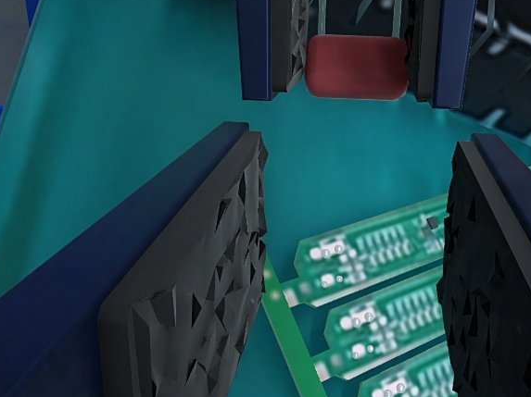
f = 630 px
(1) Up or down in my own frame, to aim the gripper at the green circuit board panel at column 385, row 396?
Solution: Down
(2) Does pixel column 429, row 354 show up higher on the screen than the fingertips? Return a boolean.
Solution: False
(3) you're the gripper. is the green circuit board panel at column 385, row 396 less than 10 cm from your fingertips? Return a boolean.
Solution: True
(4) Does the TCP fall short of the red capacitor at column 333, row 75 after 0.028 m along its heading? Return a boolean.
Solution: False
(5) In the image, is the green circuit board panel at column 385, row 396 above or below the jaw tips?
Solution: Below
